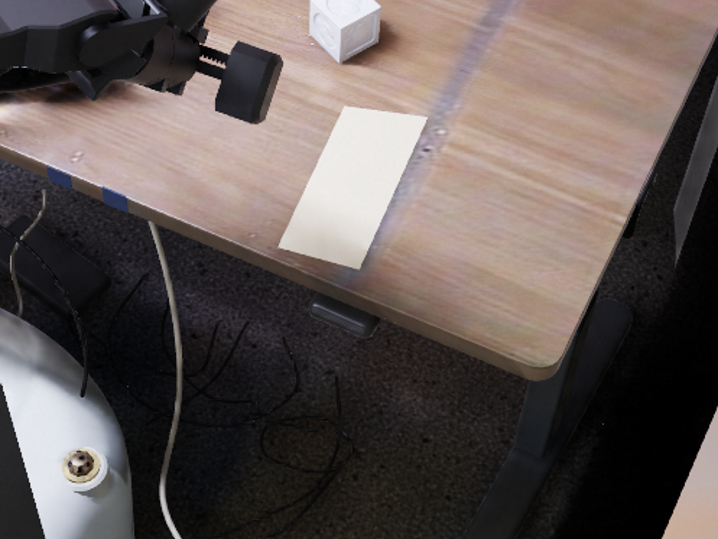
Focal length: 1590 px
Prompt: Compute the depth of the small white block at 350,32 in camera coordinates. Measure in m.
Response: 1.64 m.

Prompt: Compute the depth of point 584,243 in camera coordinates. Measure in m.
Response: 1.55 m.

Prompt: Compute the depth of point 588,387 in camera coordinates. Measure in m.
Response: 2.41 m.

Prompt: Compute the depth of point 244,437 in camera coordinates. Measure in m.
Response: 2.38 m.

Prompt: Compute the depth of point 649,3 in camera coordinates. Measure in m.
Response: 1.73 m.

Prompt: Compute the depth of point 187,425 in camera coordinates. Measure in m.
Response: 2.39 m.

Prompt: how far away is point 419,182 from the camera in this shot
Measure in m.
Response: 1.58 m.

